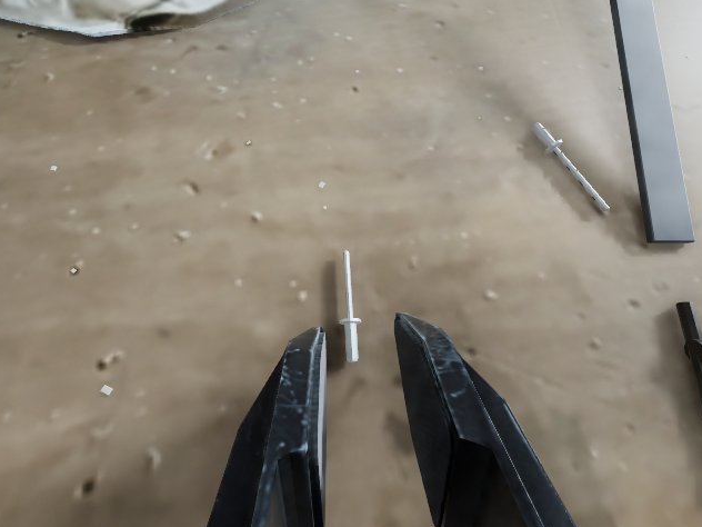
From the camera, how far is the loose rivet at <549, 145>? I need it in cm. 14.4 centimetres.
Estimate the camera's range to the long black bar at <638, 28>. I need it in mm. 143 millimetres.
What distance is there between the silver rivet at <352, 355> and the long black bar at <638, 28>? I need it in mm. 185 millimetres.
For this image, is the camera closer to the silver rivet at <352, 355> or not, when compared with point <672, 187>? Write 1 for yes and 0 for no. 1
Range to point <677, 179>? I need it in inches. 5.2 inches.
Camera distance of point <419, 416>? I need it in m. 0.073 metres.
